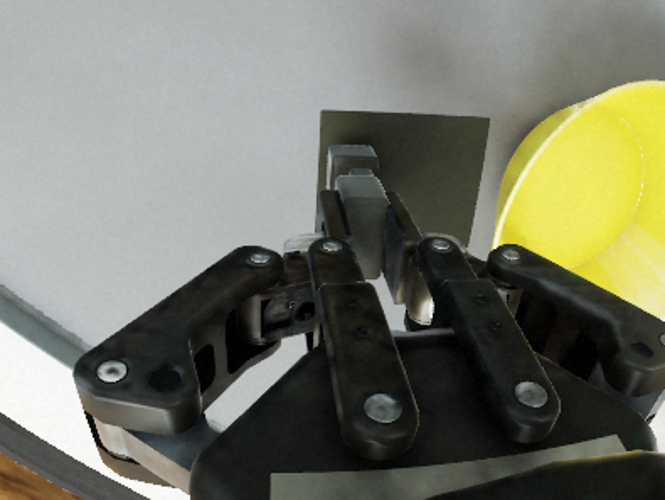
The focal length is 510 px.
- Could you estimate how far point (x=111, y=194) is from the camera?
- The camera is 28.3 cm from point (x=111, y=194).
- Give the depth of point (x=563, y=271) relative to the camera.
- 12.1 cm, roughly.
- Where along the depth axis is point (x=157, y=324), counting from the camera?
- I'd say 9.5 cm.
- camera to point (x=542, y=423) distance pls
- Point (x=542, y=423) sits about 7.4 cm away.
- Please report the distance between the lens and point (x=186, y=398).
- It's 8.0 cm away.
